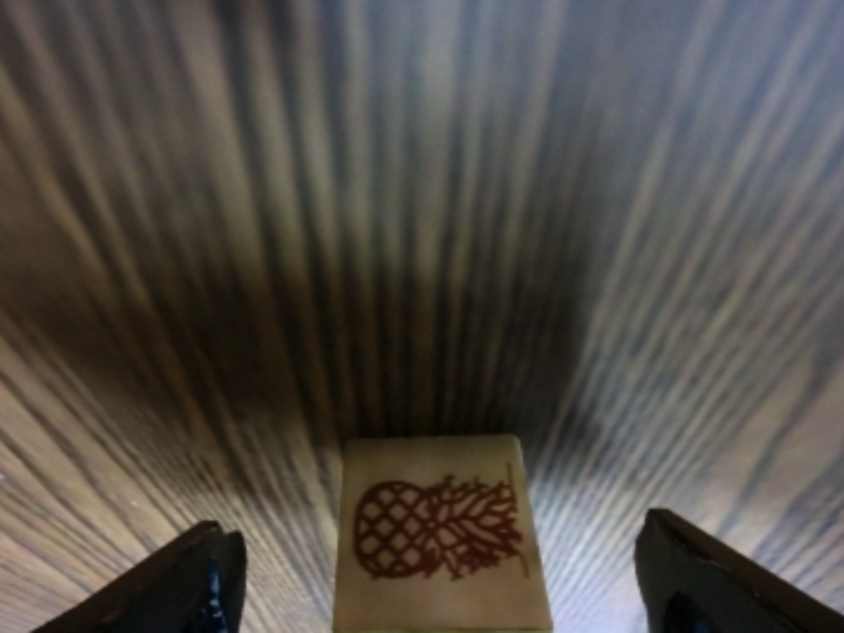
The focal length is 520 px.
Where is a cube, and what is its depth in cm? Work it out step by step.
Pixel: (446, 601)
Endpoints: (338, 554), (539, 554)
Apparent size = 539 - 338 = 201 px
Real size ≈ 2.9 cm
Depth = focal length * real size / apparent size = 520 * 2.9 / 201 = 7.5 cm
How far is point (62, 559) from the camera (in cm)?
13.5
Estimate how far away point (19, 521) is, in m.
0.118
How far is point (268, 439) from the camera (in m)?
0.091
